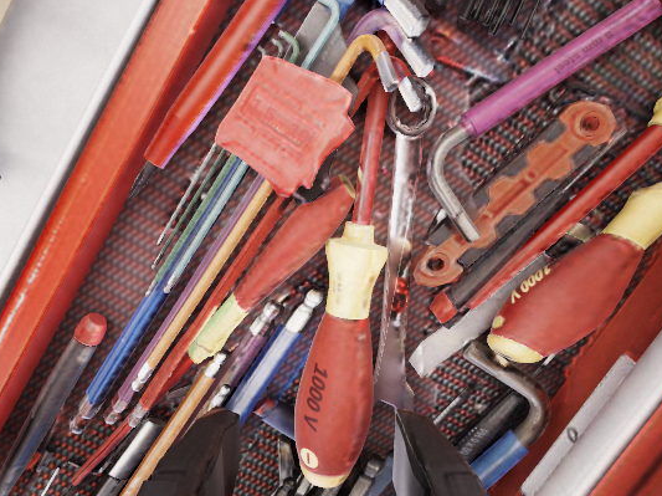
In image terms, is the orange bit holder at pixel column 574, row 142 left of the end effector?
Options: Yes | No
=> No
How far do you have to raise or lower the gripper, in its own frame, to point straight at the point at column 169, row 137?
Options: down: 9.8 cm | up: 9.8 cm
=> up: 9.8 cm
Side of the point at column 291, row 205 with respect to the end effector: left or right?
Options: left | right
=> left
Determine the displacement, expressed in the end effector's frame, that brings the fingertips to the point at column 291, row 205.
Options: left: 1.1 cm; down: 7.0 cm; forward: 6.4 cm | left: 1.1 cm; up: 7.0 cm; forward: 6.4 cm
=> left: 1.1 cm; up: 7.0 cm; forward: 6.4 cm
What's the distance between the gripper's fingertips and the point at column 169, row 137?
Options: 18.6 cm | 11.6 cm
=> 11.6 cm
